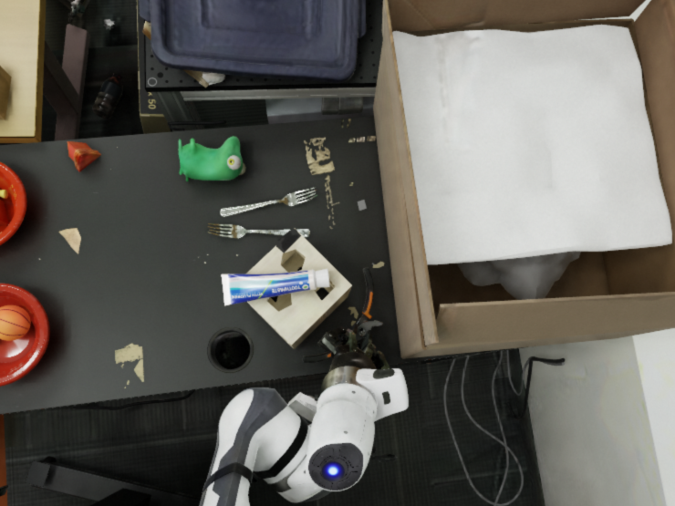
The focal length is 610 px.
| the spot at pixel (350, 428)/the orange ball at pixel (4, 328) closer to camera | the spot at pixel (350, 428) |
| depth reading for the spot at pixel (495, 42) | 38.3 inches |
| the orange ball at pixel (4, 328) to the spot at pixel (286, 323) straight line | 19.1 inches |
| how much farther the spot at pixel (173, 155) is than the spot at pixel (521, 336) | 13.1 inches |
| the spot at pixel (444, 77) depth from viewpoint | 37.5 inches |
